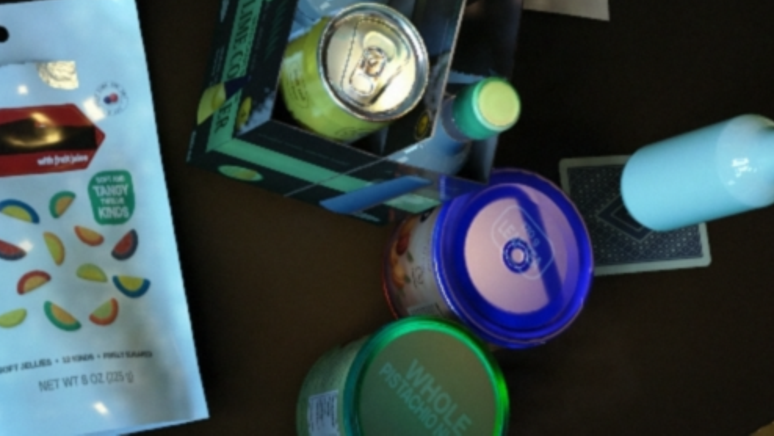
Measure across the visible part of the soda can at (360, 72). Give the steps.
Physical size ≈ 6.5 cm
Edges: (285, 56), (425, 87)
Size in the image = √((425 − 285)² + (87 − 56)²) = 143 px
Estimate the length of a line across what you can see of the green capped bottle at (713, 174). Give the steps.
Physical size ≈ 4.8 cm
Edges: (701, 127), (725, 217)
Size in the image = √((725 − 701)² + (217 − 127)²) = 93 px
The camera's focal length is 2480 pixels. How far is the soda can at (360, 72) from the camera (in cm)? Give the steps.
Distance = focal length × physical size / size in the image = 2480 × 6.5 / 143 = 112.7 cm
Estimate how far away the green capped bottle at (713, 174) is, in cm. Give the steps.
Distance = focal length × physical size / size in the image = 2480 × 4.8 / 93 = 128.0 cm
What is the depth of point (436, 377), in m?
1.184
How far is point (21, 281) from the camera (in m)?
1.125
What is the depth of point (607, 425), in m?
1.302
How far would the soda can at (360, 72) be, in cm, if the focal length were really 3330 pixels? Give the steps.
Distance = focal length × physical size / size in the image = 3330 × 6.5 / 143 = 151.4 cm
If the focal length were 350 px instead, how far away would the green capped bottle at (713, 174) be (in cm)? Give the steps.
Distance = focal length × physical size / size in the image = 350 × 4.8 / 93 = 18.1 cm
